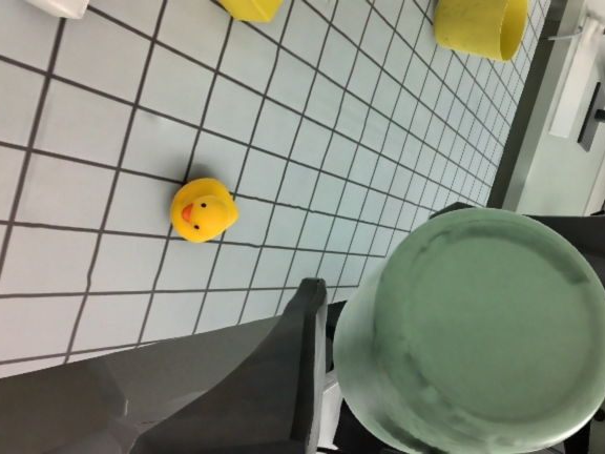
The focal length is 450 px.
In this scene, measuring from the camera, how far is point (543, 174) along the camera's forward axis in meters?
1.066

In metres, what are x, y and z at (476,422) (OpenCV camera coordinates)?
(0.036, 0.041, 0.091)

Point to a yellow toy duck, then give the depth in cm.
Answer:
[203,222], 28.8 cm

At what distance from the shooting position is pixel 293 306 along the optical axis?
99 millimetres

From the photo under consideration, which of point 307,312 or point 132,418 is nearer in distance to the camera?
point 307,312

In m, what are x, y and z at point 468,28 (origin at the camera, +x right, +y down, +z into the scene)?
(0.174, -0.207, 0.455)

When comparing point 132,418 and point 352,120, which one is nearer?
point 352,120

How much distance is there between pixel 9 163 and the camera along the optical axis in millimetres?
235

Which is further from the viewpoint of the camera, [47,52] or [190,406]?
[47,52]

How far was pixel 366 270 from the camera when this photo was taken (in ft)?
1.804

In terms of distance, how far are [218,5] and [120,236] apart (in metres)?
0.159

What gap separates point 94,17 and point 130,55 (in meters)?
0.025

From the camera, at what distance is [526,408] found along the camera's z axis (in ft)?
0.302

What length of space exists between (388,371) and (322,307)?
2.1cm

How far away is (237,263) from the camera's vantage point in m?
0.377

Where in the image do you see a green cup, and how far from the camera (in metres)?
(497, 286), 0.102 metres

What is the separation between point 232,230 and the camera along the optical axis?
36.1 cm

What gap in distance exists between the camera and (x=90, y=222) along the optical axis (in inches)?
10.80

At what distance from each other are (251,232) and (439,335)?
289 mm
